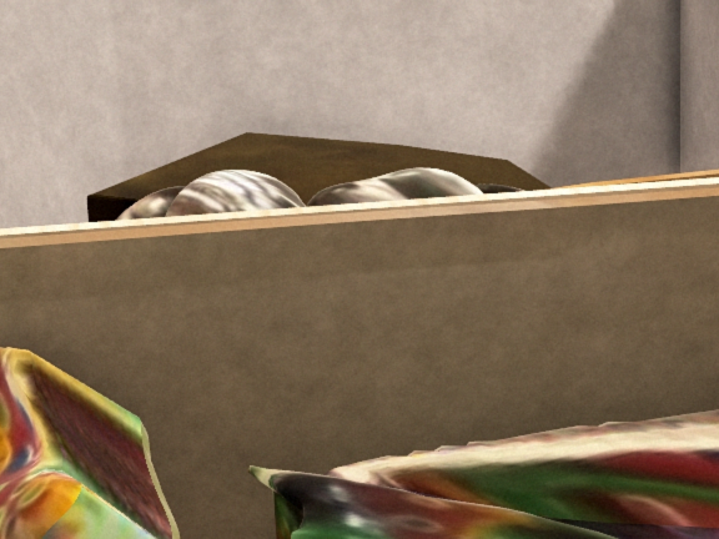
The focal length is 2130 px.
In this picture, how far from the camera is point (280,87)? 738 millimeters
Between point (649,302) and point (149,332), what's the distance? 111 millimeters
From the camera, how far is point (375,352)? 464 millimeters
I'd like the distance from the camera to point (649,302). 471 millimeters
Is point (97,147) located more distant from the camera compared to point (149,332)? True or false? True
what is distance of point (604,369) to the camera 477 millimeters
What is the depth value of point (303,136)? 742 millimeters
